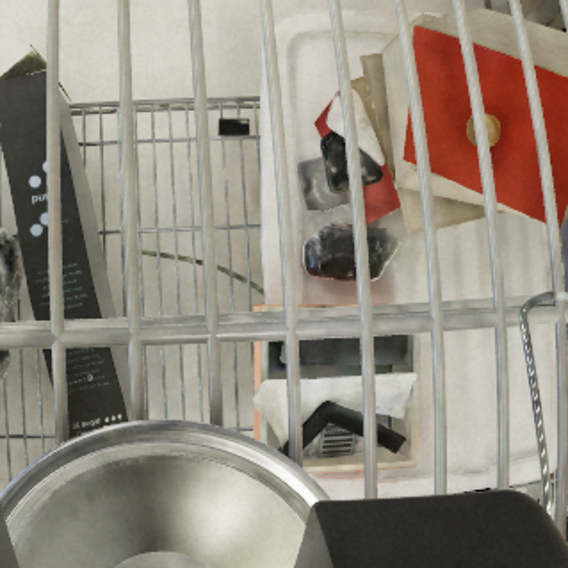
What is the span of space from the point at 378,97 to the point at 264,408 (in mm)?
255

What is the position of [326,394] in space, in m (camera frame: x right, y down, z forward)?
(0.034, 0.085, 0.532)

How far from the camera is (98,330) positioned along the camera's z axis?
0.554ft

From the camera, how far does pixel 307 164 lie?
618 mm

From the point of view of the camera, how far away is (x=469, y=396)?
63.2 centimetres

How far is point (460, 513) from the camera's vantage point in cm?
5.0

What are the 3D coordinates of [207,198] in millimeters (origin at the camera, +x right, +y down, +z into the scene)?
(-19, -22, 175)

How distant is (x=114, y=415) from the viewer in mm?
620

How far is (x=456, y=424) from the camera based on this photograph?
627mm

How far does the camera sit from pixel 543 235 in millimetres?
658

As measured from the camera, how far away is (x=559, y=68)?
1.170ft

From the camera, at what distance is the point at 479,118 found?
190 mm

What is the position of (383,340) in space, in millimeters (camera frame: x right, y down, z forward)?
(82, 46, 561)
